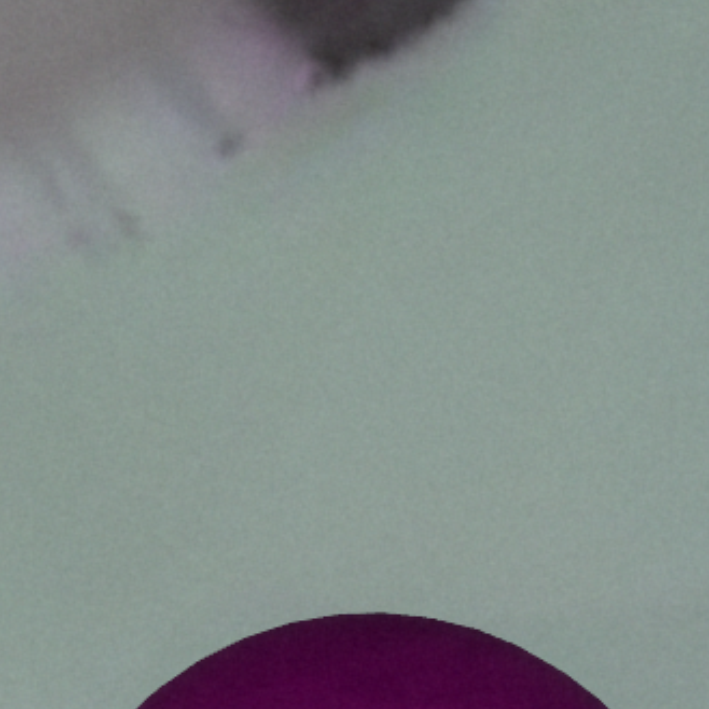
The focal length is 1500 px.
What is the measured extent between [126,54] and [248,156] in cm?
1.1

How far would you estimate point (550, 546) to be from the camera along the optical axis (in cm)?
12.9

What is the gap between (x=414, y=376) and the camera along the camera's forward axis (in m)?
0.121

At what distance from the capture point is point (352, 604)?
134 millimetres

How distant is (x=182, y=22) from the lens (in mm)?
107

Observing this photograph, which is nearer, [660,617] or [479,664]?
[479,664]

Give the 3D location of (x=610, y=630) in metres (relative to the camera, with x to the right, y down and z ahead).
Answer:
(0.023, 0.025, 0.133)

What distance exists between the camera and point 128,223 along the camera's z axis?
0.115 meters

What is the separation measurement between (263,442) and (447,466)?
0.051 feet

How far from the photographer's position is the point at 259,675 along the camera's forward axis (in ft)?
0.361

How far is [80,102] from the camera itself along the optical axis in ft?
0.363

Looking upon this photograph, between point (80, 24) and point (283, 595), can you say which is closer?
point (80, 24)

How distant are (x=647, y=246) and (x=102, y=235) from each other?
0.041m

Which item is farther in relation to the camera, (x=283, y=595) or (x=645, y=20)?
(x=283, y=595)

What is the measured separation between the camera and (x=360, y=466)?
126 mm

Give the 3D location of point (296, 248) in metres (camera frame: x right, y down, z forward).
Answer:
(-0.004, -0.008, 0.116)

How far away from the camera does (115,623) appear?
5.40 inches

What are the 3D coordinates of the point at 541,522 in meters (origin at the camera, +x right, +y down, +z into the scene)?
(0.016, 0.014, 0.128)

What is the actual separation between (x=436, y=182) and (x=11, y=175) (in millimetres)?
32
